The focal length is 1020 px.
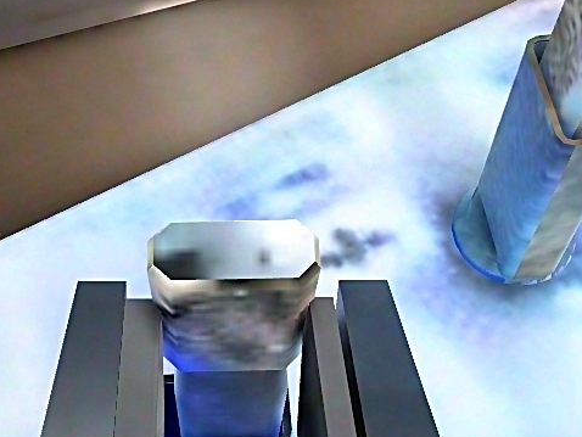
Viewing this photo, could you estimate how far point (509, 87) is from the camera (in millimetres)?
186

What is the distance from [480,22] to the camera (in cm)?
19.4

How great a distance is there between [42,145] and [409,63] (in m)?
0.070

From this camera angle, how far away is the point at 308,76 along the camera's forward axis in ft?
0.671

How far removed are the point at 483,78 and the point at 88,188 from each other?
7.4 cm

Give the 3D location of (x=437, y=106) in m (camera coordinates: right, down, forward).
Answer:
(0.025, -0.020, 0.183)

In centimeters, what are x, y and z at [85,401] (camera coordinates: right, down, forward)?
(-1.5, 1.3, 7.3)

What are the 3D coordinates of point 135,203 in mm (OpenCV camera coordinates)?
(-26, -2, 169)

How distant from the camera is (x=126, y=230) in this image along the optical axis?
0.166 meters

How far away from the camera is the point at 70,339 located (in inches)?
3.09

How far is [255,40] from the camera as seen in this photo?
208mm

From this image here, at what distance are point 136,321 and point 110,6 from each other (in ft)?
0.442

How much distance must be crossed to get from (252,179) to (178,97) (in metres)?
0.036

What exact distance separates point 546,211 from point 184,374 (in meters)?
0.071

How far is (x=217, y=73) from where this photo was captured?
20.4 centimetres

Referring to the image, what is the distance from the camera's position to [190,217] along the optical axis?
0.553ft

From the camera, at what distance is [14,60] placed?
0.666ft
